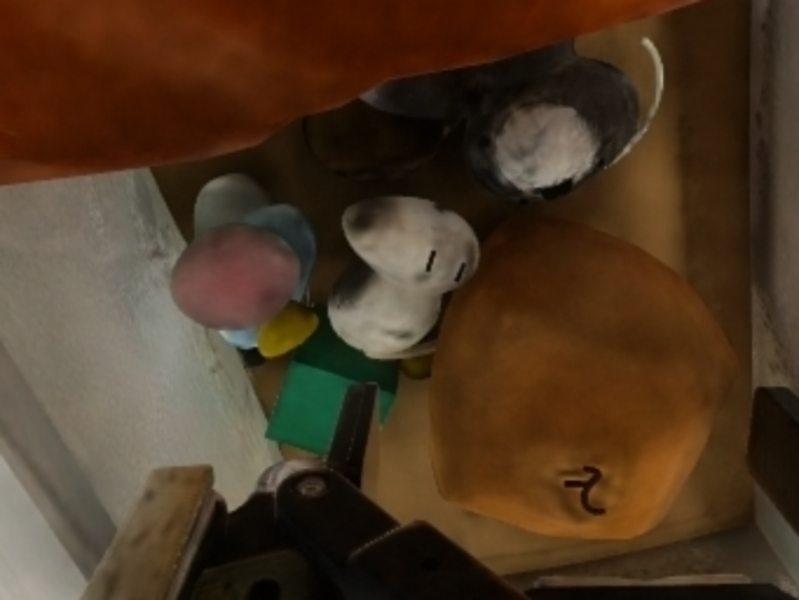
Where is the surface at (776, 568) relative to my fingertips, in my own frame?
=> right 8.3 cm, down 8.4 cm, forward 3.7 cm
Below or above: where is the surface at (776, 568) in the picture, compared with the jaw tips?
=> below
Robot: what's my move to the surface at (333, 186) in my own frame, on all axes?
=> left 5.7 cm, up 4.7 cm, forward 2.6 cm
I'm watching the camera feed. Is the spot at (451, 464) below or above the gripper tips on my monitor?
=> below
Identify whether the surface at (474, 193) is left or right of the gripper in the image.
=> left
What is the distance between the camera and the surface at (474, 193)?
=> 18.2 cm
